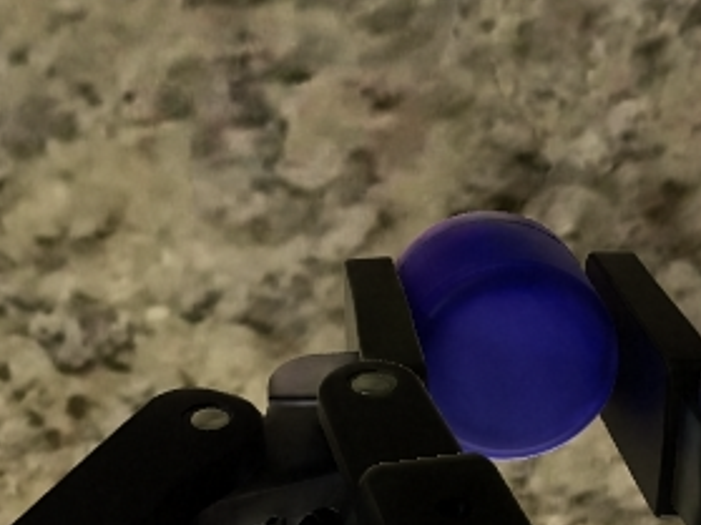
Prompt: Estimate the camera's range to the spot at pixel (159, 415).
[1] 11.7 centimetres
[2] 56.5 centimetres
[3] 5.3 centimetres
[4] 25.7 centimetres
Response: [1] 11.7 centimetres

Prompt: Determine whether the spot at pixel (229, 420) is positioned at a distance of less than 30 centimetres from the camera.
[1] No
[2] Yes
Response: [2] Yes

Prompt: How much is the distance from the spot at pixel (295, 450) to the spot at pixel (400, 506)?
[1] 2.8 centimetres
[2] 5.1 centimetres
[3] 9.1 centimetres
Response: [1] 2.8 centimetres

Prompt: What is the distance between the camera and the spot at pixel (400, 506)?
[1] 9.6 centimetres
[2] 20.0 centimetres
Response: [1] 9.6 centimetres

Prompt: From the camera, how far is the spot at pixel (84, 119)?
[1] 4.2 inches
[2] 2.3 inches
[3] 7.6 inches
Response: [3] 7.6 inches

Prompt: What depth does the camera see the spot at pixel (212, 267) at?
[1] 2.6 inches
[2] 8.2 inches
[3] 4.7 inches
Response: [2] 8.2 inches

